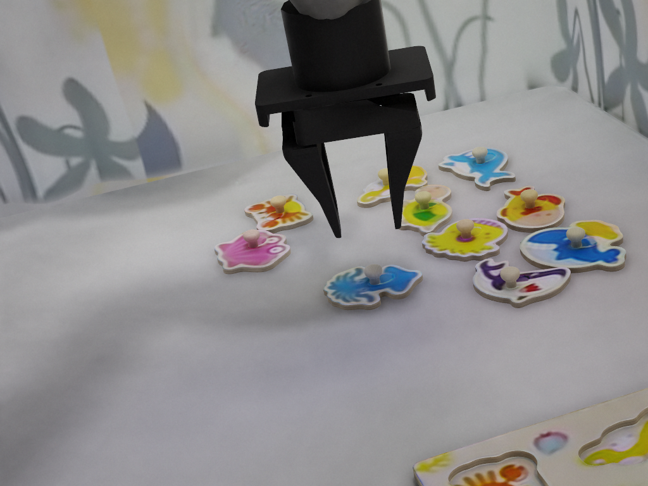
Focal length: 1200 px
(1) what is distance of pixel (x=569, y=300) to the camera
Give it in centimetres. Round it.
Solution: 73 cm
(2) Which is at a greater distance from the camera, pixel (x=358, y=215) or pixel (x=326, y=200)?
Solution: pixel (x=358, y=215)
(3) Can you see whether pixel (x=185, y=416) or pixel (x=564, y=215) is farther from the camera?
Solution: pixel (x=564, y=215)
